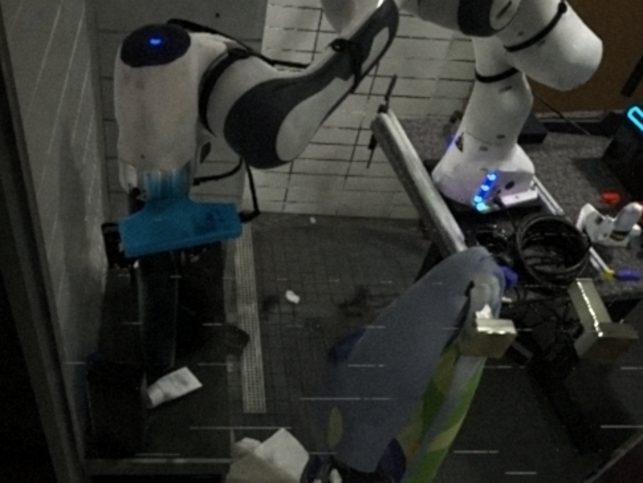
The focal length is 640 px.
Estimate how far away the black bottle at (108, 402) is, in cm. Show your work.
Physical size ≈ 7.4 cm
Opposite edges: (88, 402), (146, 402)
Size in pixels = 146 − 88 = 58 px
Distance = focal length × physical size / size in pixels = 640 × 7.4 / 58 = 81.7 cm
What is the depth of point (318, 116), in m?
0.680
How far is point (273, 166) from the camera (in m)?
0.688
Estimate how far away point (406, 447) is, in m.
1.241
